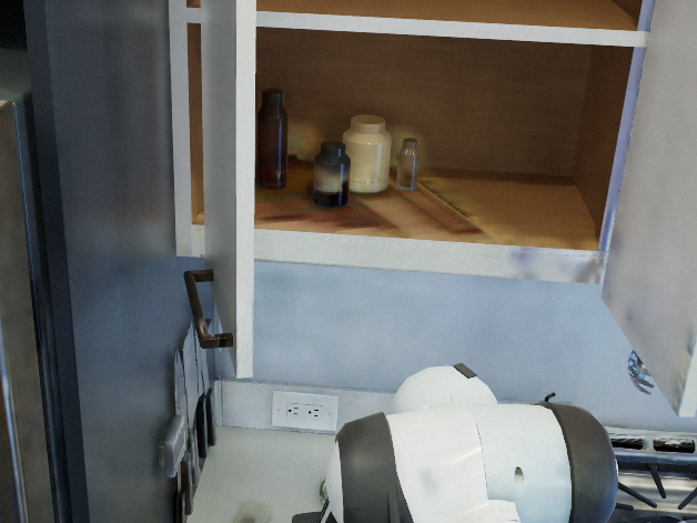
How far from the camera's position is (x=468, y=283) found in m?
1.684

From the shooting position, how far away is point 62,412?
0.927 metres

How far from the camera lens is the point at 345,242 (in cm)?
131.3

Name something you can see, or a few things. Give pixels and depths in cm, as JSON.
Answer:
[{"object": "kitchen knife", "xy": [190, 378], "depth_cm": 146.4}]

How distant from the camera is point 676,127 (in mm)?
1040

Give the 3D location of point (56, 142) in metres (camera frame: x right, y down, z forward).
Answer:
(-0.254, -0.103, 0.808)

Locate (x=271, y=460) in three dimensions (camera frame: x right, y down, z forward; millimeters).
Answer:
(-143, 368, 1730)

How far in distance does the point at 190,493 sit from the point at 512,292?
2.166 ft

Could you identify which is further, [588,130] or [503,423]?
[588,130]

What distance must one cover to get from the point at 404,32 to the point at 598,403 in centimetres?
89.9

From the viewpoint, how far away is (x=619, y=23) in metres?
1.214

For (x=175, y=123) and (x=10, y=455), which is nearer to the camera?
(x=10, y=455)

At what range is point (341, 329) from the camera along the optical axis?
68.36 inches

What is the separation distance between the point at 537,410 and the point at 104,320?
494 mm

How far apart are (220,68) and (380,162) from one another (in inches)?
18.72

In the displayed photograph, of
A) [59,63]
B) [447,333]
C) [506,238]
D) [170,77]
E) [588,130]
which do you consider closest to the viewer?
[59,63]

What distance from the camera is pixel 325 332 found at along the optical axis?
5.712ft

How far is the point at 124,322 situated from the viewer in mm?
1079
